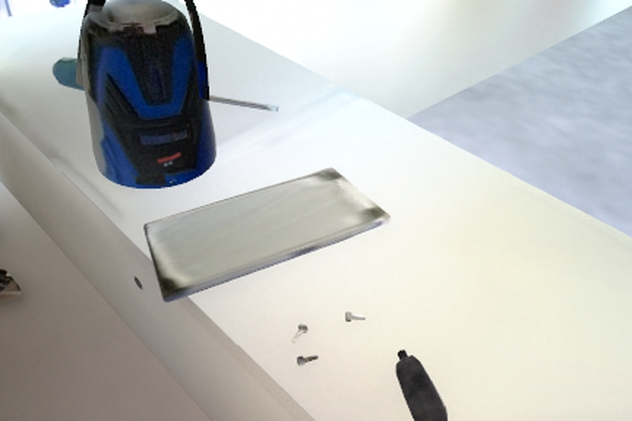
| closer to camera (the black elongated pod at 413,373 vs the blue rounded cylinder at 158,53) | the black elongated pod |
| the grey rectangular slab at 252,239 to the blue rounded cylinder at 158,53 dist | 14.4 cm |
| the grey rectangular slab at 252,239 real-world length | 16.8 cm |
